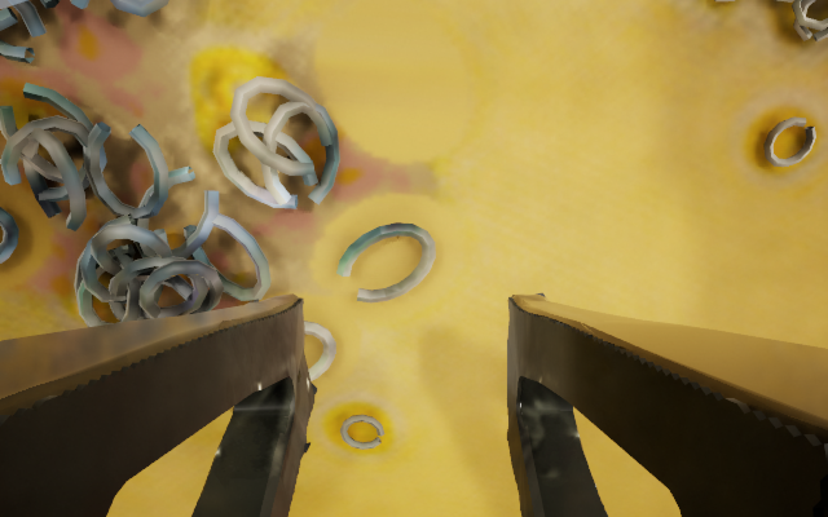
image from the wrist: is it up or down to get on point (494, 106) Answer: up
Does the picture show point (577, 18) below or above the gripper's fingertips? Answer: above
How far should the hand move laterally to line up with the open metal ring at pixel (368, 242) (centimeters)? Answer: 0.7 left
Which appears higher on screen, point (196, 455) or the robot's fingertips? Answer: the robot's fingertips
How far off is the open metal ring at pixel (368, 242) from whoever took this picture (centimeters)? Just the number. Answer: 12.5
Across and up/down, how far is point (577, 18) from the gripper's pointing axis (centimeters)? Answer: 2.8 right; 4.2 up
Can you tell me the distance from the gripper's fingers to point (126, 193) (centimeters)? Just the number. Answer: 6.2
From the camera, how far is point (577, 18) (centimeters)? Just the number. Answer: 11.4
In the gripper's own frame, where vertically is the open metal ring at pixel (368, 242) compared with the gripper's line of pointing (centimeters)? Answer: 0.4 up
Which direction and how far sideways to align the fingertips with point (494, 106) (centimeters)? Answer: 1.5 right
